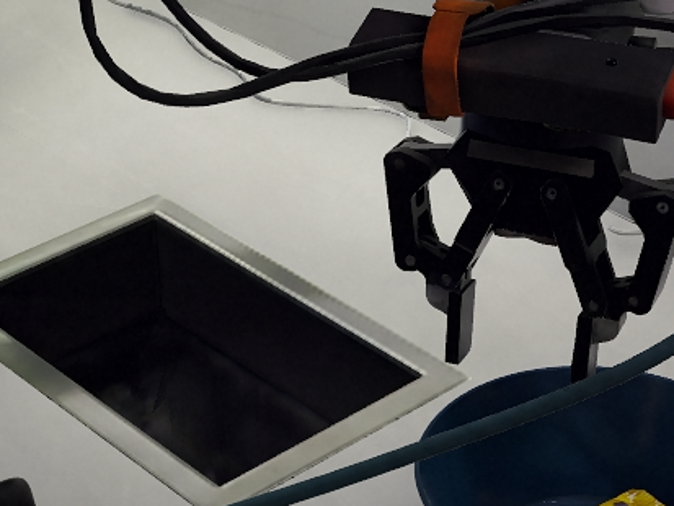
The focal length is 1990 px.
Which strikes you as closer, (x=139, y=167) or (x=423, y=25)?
(x=423, y=25)

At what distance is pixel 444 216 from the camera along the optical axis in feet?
4.244

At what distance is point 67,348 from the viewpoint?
129.3 centimetres

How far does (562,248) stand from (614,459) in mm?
173

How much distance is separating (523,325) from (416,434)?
126 mm

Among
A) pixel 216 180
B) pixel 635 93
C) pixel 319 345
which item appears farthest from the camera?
pixel 216 180

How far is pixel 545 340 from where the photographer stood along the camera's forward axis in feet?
3.841

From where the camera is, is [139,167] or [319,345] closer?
[319,345]

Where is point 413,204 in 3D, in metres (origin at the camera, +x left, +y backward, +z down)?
(-0.036, -0.933, -0.023)

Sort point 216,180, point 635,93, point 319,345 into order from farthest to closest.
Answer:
point 216,180
point 319,345
point 635,93

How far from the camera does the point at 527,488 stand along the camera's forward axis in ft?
3.384

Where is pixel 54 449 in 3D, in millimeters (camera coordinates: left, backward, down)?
(154, -1085, 107)

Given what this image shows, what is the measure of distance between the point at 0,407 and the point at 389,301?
0.804 feet

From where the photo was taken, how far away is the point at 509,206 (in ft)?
3.000

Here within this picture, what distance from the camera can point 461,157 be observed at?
91.7 cm

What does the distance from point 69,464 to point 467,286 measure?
262mm

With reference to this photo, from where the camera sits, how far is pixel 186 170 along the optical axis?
53.13 inches

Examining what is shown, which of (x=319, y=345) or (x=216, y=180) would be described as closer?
(x=319, y=345)

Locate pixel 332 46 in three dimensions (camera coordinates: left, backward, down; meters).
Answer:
(0.004, -1.450, -0.150)

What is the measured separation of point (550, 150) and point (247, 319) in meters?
0.403

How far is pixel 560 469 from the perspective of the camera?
3.397 feet

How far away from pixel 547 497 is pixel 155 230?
0.380 m

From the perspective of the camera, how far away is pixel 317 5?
1445 millimetres
